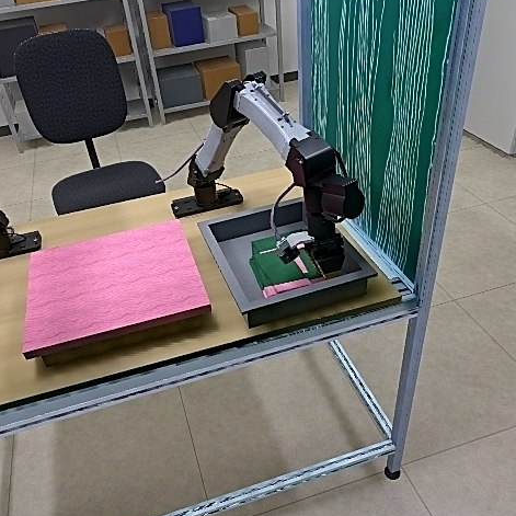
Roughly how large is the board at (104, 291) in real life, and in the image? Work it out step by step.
Real size ~ 36.0 cm
Edges: (25, 313), (196, 268)
Size in pixels = sqrt((196 - 25)**2 + (313 - 268)**2) = 177 px
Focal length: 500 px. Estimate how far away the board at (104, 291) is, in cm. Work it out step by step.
Depth = focal length * real size / size in pixels = 500 * 36.0 / 177 = 101.7 cm
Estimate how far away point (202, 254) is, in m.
1.25
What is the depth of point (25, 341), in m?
0.96
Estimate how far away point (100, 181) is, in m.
2.22
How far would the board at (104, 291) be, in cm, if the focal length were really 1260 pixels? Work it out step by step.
Depth = focal length * real size / size in pixels = 1260 * 36.0 / 177 = 256.3 cm
